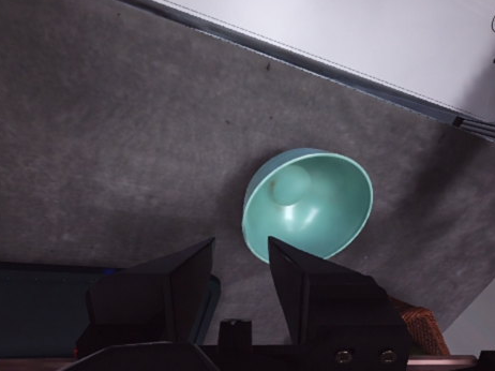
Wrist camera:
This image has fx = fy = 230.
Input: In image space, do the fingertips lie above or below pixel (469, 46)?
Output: Below.
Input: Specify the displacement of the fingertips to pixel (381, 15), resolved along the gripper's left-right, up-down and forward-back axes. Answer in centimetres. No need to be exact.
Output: 12 centimeters right, 17 centimeters up, 8 centimeters forward.
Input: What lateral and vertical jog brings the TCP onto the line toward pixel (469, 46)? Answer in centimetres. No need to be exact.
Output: 22 centimeters right, 15 centimeters up.
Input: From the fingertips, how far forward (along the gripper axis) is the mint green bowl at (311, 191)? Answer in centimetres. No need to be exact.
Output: 10 centimeters.
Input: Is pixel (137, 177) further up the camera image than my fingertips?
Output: Yes.
